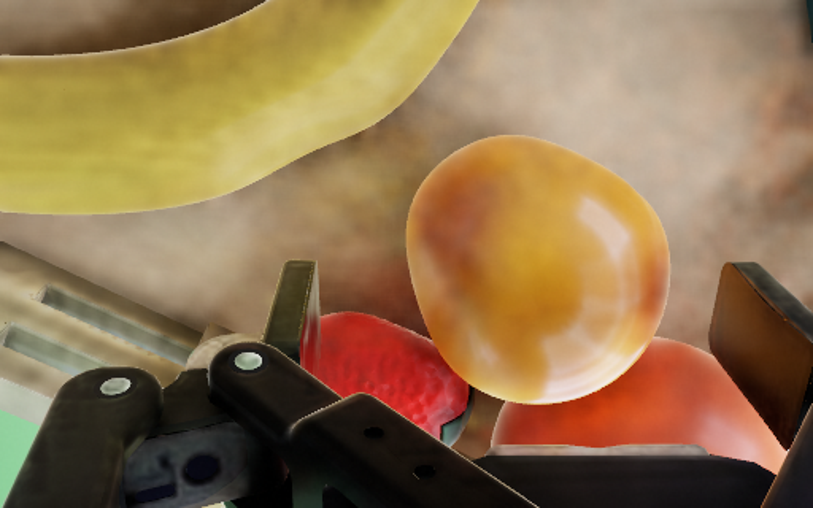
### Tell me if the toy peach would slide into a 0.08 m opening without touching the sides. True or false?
True

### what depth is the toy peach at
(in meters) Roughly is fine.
Approx. 0.15 m

